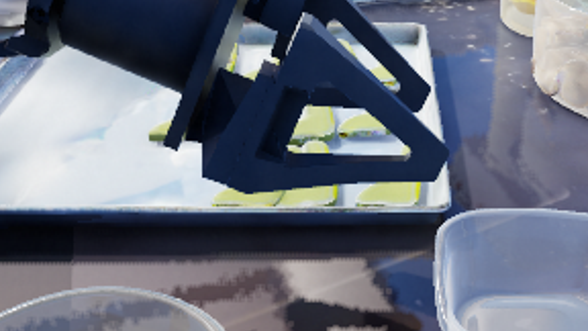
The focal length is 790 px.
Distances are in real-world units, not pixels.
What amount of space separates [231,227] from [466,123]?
18.1 centimetres

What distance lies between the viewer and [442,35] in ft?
2.126

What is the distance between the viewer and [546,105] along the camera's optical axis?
21.03 inches

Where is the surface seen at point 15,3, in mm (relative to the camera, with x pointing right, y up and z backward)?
(-232, 137, -707)

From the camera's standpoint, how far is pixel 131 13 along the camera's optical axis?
309 mm

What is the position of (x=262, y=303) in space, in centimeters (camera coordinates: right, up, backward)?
(-1.4, -6.6, -38.0)

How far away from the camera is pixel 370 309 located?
370 millimetres

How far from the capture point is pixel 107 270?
1.347 ft

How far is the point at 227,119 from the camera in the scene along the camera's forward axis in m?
0.308

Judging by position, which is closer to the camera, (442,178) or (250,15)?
(250,15)

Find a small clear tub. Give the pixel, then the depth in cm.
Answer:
[540,321], 35.1 cm

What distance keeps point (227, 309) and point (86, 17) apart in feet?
0.486

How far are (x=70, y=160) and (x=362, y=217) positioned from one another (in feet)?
0.629

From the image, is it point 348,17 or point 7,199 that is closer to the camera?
point 348,17

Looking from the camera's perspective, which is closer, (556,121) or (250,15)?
(250,15)

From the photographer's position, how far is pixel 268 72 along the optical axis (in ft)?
0.912

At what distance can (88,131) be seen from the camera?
532 mm

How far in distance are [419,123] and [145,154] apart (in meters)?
0.250
